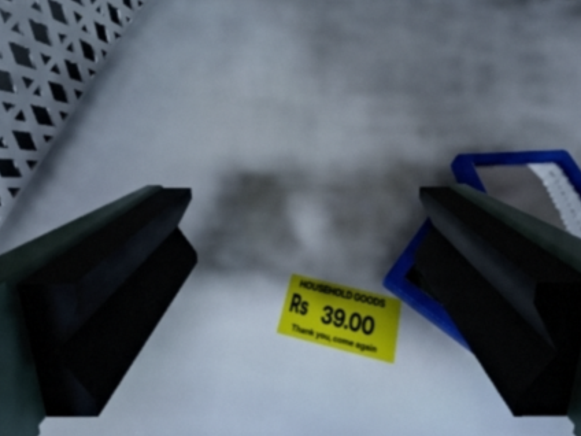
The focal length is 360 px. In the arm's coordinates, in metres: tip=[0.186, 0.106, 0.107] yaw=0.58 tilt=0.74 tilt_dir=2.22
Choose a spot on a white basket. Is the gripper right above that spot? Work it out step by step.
White basket: at (274, 132)
Where the gripper would land: (309, 241)
Gap right in the picture: about -0.014 m
Gap up in the picture: about 0.045 m
Picture right, in the arm's axes = (cos(yaw), sin(yaw)) = (cos(0.58), sin(0.58)) = (0.836, 0.548)
Picture up, in the arm's axes = (-sin(yaw), cos(yaw)) = (-0.548, 0.836)
Move = gap right * picture right + gap up * picture up = -0.014 * (0.836, 0.548) + 0.045 * (-0.548, 0.836) = (-0.036, 0.030) m
Goal = tip + move = (0.186, 0.106) + (-0.036, 0.030) = (0.150, 0.136) m
Distance to move = sqrt((-0.036)^2 + 0.030^2) = 0.047 m
Lined up (within 0.02 m)? 0.047 >= 0.02, so no
